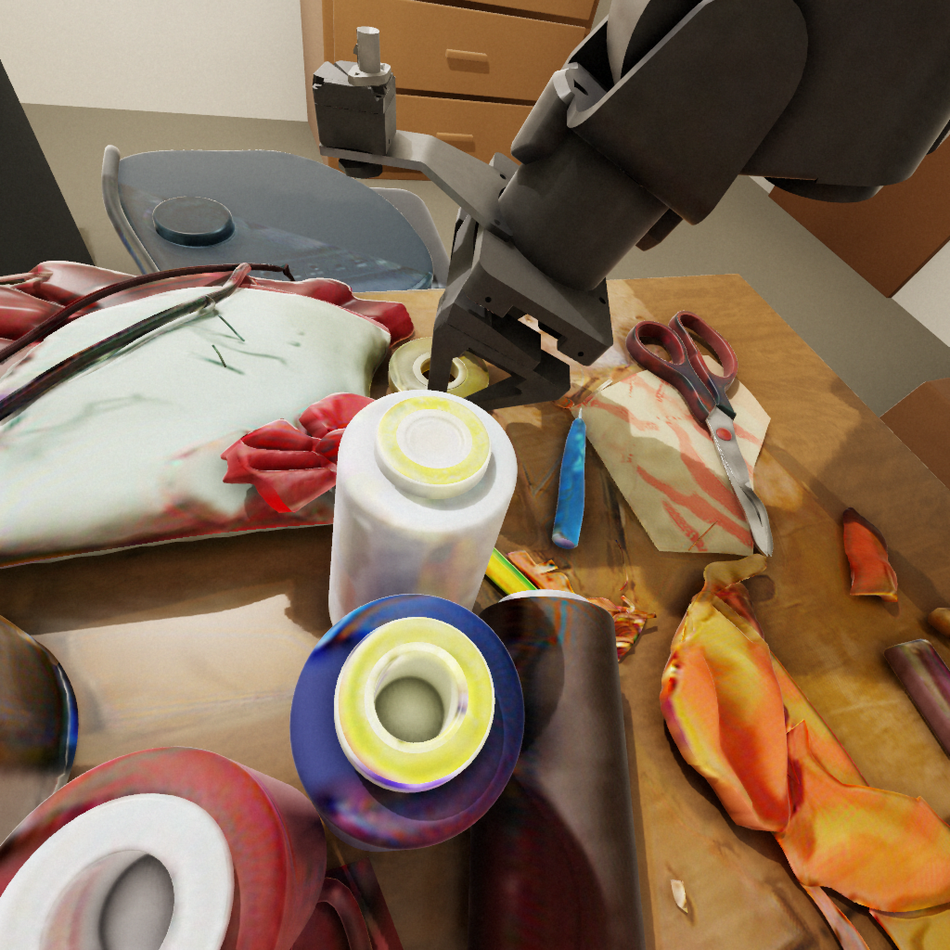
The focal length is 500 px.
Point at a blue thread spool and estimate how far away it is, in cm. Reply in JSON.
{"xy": [376, 734], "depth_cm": 8.7}
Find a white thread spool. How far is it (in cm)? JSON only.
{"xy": [391, 528], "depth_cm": 11.8}
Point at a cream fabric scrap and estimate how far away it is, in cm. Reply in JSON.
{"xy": [687, 466], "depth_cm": 29.6}
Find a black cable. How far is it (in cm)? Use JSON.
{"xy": [6, 405], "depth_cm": 18.8}
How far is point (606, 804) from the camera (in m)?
0.145
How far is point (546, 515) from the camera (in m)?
0.260
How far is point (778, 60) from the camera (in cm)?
13.8
